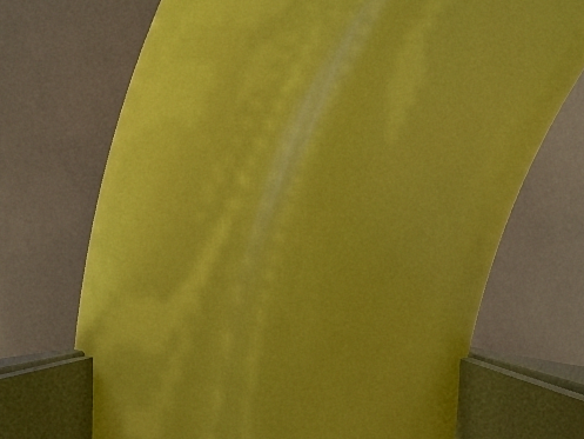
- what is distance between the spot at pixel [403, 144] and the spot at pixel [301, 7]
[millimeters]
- 14 mm.
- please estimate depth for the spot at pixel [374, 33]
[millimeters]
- 85 mm.
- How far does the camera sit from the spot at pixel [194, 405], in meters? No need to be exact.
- 0.09 m.
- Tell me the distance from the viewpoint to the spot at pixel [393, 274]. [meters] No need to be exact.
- 0.09 m.
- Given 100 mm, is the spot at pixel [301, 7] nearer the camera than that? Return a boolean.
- True
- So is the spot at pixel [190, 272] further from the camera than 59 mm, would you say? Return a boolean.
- True
